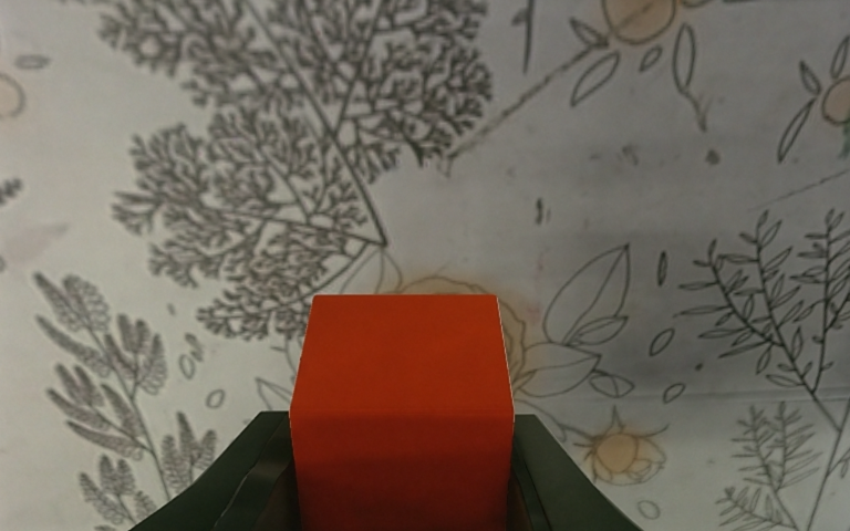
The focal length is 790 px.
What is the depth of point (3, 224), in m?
0.139
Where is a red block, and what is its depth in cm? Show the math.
Position in the image: (393, 410)
Edge pixels: (289, 412), (514, 412)
Apparent span = 514 - 289 = 225 px
Actual span ≈ 2.5 cm
Depth = focal length × actual span / apparent span = 790 × 2.5 / 225 = 8.8 cm
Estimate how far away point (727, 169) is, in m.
0.141
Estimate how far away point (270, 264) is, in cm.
14.7
